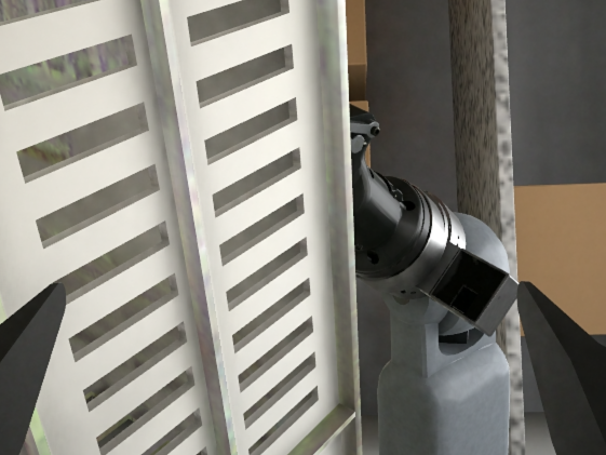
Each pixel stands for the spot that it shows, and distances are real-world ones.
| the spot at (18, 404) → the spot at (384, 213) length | 32.4 cm |
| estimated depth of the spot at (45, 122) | 19.4 cm |
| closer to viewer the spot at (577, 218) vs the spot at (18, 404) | The spot at (18, 404) |
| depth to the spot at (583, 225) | 152.4 cm |
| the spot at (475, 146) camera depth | 169.3 cm |
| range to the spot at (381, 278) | 47.4 cm |
